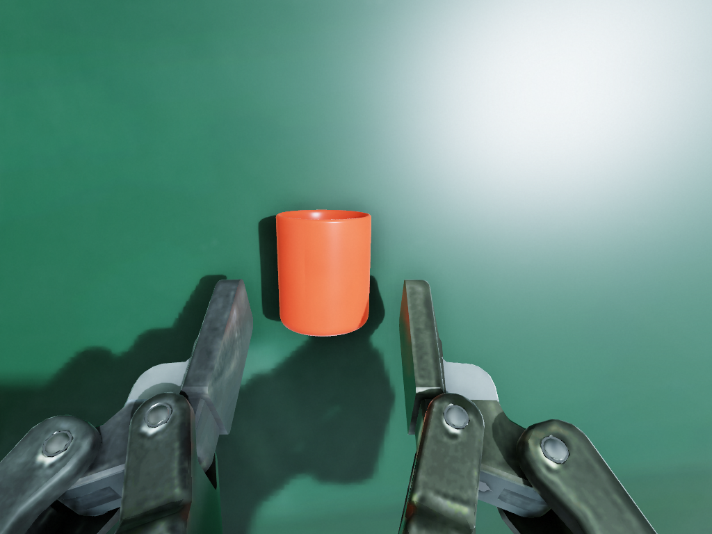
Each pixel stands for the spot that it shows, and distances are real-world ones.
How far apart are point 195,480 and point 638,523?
0.255 ft

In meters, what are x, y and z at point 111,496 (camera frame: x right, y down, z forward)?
(-0.051, 0.048, 0.084)

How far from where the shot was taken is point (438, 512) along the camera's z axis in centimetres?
6.8

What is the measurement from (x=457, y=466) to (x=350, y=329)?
5.5 centimetres

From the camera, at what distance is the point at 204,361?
0.095 metres

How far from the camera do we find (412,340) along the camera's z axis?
0.099m

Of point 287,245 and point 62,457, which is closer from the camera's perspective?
point 62,457

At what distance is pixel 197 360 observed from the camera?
0.311 feet

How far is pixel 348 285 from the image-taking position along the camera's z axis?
11.8cm

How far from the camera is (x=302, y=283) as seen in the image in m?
0.116

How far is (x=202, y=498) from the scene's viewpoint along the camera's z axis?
7.8cm

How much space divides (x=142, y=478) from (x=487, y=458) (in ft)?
0.215

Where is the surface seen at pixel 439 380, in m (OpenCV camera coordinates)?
(0.019, 0.026, 0.091)

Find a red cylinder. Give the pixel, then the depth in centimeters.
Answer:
(338, 297), 11.7 centimeters

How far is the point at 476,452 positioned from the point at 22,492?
82mm

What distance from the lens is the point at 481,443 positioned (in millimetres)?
78

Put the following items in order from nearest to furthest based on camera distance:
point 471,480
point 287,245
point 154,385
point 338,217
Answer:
point 471,480 < point 154,385 < point 287,245 < point 338,217

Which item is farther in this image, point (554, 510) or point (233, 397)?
point (233, 397)
